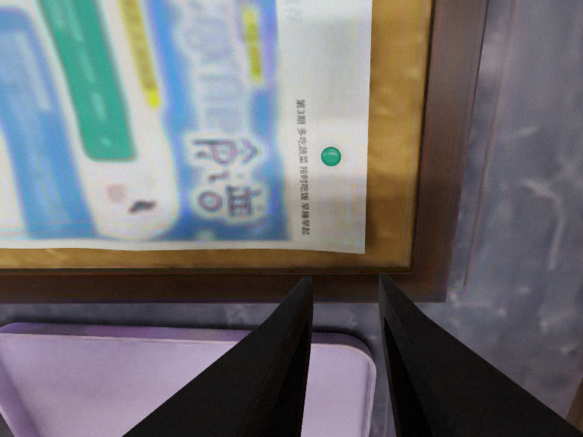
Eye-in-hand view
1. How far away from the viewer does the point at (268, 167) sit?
about 6.4 in
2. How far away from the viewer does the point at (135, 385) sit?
about 11.8 in
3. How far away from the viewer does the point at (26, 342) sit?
about 11.5 in
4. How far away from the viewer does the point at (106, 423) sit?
about 13.1 in
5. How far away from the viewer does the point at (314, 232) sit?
about 6.9 in
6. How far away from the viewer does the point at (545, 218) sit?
about 6.2 in
